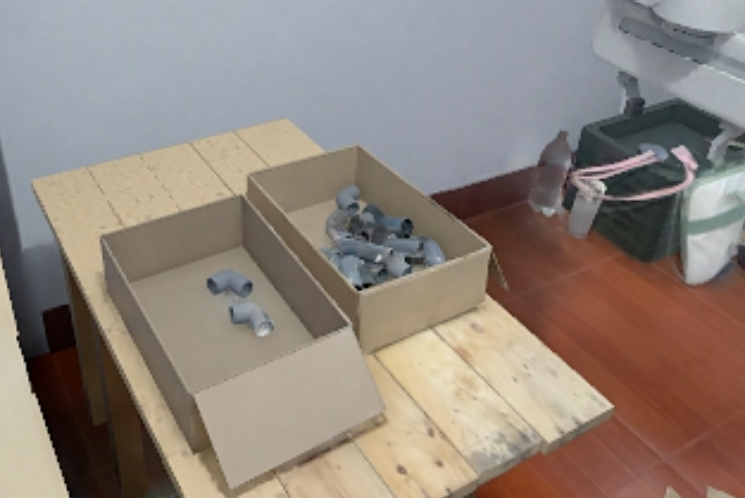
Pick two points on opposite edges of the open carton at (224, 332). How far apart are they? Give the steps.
Real size ≈ 22.3 cm
Opposite edges: (149, 371), (318, 284)
Size in pixels = √((318 − 149)² + (371 − 284)²) = 190 px
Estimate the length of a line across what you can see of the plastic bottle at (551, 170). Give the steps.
Real size ≈ 24.5 cm
Opposite edges: (538, 209), (565, 131)
Size in pixels = √((565 − 538)² + (209 − 131)²) = 83 px
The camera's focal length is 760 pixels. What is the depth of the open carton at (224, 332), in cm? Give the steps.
Distance from the camera = focal length × real size ÷ size in pixels = 760 × 22.3 ÷ 190 = 89.2 cm
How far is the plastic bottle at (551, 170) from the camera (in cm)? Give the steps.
Distance from the camera = focal length × real size ÷ size in pixels = 760 × 24.5 ÷ 83 = 224.3 cm
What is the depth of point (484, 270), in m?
0.999
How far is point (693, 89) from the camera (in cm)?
68.5
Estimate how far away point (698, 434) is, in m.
1.560
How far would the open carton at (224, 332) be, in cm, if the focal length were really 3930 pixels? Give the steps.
Distance from the camera = focal length × real size ÷ size in pixels = 3930 × 22.3 ÷ 190 = 461.3 cm
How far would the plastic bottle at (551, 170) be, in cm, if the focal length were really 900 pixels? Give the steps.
Distance from the camera = focal length × real size ÷ size in pixels = 900 × 24.5 ÷ 83 = 265.7 cm
